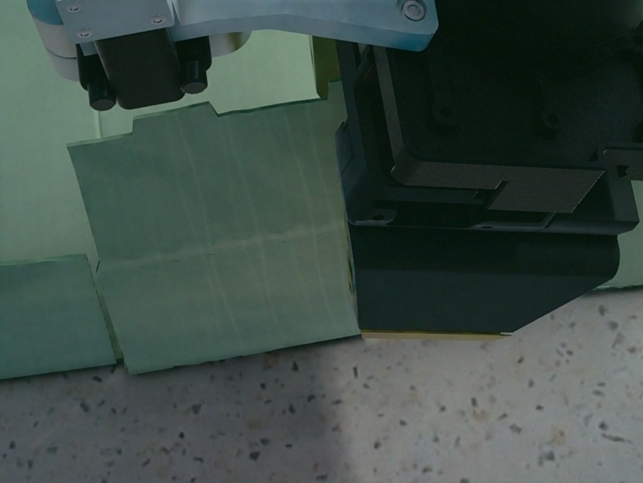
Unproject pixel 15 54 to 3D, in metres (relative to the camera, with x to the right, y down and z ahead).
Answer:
(-0.082, -0.050, 0.702)

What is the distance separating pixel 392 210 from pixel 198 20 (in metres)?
0.06

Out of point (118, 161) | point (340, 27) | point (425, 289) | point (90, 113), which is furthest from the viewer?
point (90, 113)

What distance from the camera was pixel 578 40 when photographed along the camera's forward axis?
0.51 meters

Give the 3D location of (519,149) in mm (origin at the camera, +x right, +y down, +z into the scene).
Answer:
(39, -18, 508)

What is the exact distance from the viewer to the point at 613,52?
523 millimetres

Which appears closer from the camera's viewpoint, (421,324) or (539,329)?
(421,324)

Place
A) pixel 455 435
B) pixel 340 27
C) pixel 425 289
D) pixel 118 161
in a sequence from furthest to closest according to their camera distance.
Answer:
1. pixel 455 435
2. pixel 118 161
3. pixel 425 289
4. pixel 340 27

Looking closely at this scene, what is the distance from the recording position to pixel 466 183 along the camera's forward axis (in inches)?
19.88

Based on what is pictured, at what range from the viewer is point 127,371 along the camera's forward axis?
64.9cm

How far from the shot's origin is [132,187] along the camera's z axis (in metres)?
0.60

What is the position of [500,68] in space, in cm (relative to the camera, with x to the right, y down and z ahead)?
(3.5, -3.4, 51.4)

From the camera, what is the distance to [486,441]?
0.63 meters

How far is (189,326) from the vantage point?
636 millimetres

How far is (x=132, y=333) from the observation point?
0.64m

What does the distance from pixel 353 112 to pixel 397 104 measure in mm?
20

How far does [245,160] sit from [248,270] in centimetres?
3.6

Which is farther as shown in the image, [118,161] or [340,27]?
[118,161]

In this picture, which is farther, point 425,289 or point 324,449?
point 324,449

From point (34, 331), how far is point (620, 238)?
5.67 inches

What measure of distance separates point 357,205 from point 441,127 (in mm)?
27

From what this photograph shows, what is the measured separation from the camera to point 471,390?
2.098 ft
